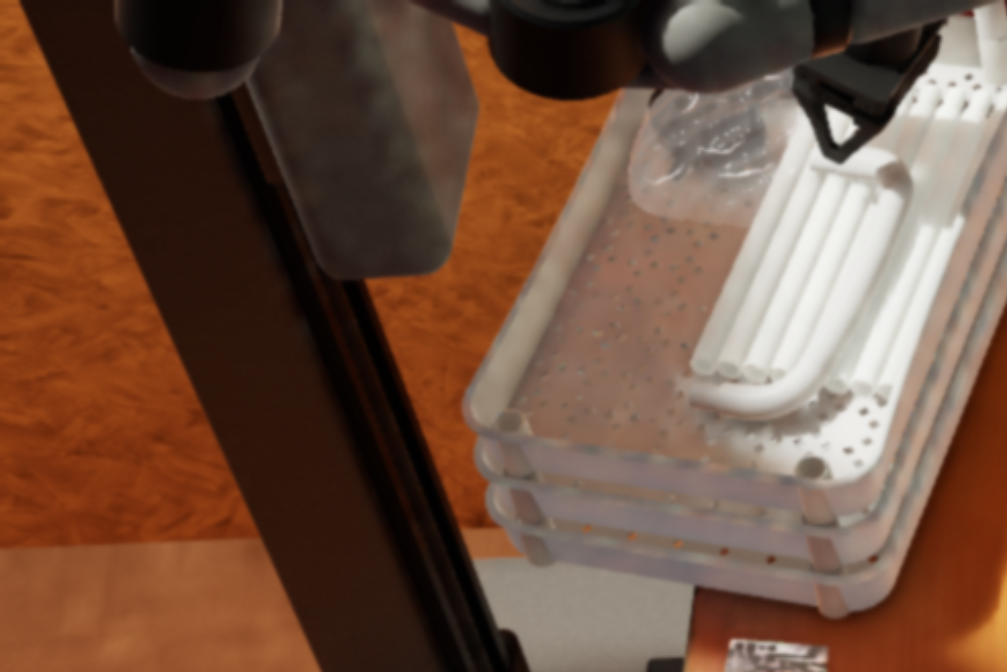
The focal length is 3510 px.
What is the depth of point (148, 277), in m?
2.38
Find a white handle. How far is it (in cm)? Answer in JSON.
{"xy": [735, 402], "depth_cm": 220.8}
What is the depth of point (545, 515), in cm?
226.3
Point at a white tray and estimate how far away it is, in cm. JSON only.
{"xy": [821, 482], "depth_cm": 212.9}
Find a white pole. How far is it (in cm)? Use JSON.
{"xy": [885, 347], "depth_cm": 222.5}
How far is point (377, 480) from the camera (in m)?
2.54
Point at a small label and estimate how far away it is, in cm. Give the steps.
Location: (754, 662)
Edges: (726, 656), (826, 664)
Size in the image = √((826 − 726)² + (664 − 656)²) = 100 px
True size ≈ 6.5 cm
Distance from the camera = focal length × true size / size in the image = 3510 × 6.5 / 100 = 228.2 cm
